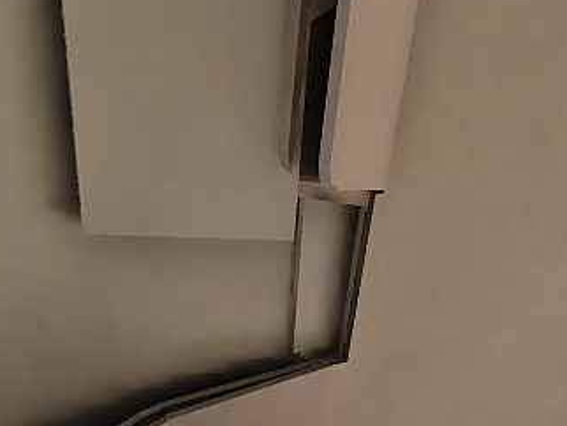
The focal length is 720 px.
Distance from the cardboard blank at pixel <136, 67> to the surface at <412, 39>? 47 mm
Distance, the surface at <87, 312> to the surface at <14, 368>? 16 mm
Who is nearer to the camera, the cardboard blank at pixel <136, 67> or the surface at <87, 312>? the cardboard blank at pixel <136, 67>
